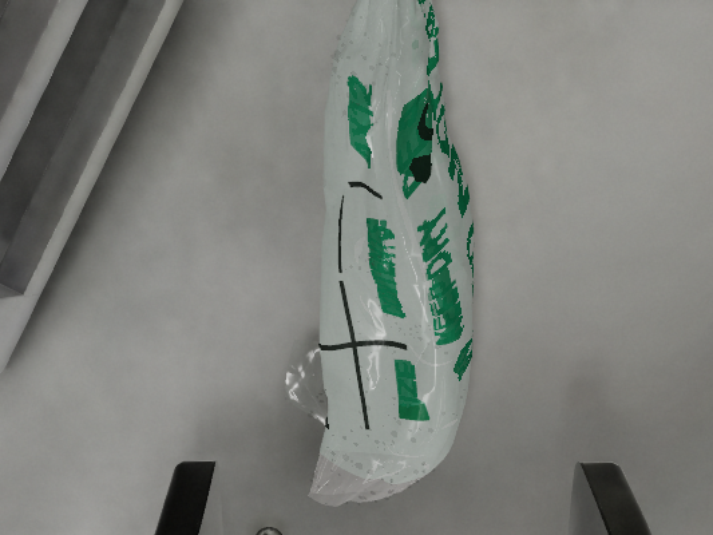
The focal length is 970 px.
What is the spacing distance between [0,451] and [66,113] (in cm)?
8.1

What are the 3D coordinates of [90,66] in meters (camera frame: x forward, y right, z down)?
(0.218, -0.060, -0.046)

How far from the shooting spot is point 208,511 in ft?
0.486

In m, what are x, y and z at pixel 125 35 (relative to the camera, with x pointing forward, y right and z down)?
(0.214, -0.051, -0.051)

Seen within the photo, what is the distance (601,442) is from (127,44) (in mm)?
141

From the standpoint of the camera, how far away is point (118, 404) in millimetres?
228

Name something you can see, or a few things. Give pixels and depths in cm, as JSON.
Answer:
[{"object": "white plastic bag", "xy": [380, 365], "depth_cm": 20.8}]

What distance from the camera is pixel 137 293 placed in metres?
0.227

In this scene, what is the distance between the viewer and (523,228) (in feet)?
0.742

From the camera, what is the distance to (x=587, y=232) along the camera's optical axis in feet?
0.741

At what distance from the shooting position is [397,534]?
0.748ft

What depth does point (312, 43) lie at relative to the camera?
0.740 ft

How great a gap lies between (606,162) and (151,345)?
115 mm

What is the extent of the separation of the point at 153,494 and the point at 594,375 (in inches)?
4.24

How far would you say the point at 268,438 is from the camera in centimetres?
22.8
